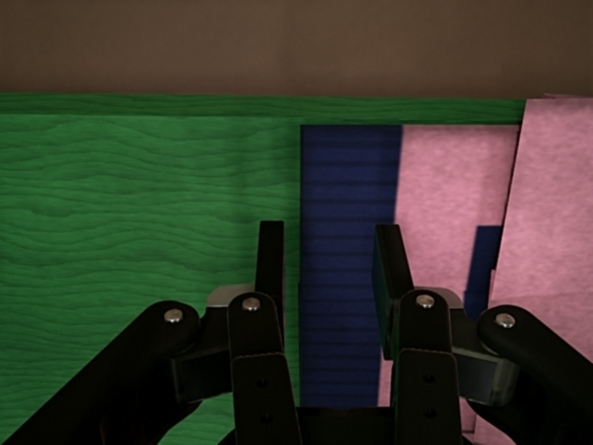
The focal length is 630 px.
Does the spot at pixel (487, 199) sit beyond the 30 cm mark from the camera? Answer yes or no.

no

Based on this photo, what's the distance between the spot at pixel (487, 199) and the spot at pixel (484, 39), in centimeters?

9.0

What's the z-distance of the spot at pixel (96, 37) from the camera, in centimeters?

26.5

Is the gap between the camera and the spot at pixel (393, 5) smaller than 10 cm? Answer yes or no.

no

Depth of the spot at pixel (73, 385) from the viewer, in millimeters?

128

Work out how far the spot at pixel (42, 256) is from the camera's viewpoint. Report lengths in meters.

0.228

